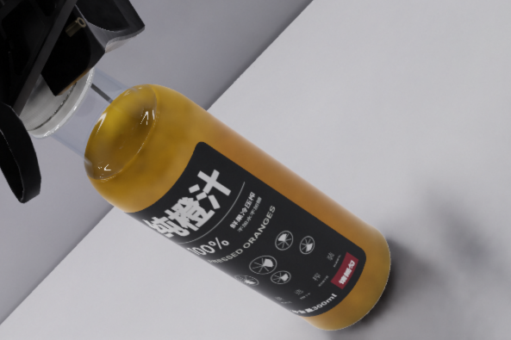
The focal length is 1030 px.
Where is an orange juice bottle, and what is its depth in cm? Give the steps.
Location: (175, 147)
Edges: (183, 248), (255, 144)
Size in pixels = sqrt((255 - 183)**2 + (248 - 144)**2) = 126 px
Physical size ~ 5.2 cm
Distance = focal length * physical size / size in pixels = 1030 * 5.2 / 126 = 42.5 cm
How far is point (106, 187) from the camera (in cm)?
40.2
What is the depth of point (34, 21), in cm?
34.0
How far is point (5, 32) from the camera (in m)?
0.34
